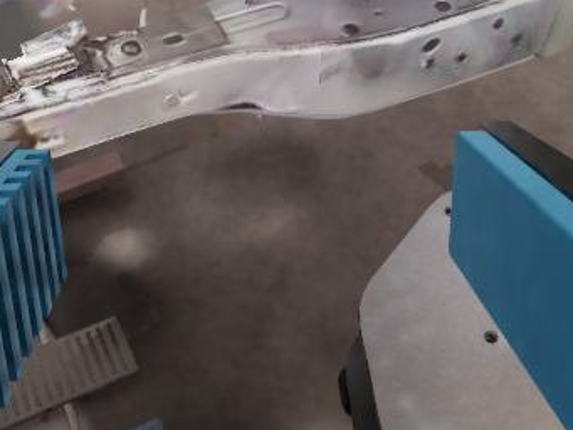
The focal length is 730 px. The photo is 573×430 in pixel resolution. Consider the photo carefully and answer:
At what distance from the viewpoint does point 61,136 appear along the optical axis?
12.91 inches

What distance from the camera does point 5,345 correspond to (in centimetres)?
6.6

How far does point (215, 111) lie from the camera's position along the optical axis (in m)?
0.366

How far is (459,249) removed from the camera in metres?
0.086

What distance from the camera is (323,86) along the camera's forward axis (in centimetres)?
36.4

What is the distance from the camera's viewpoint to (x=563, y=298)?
5.9 centimetres

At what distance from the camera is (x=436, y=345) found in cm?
68.2
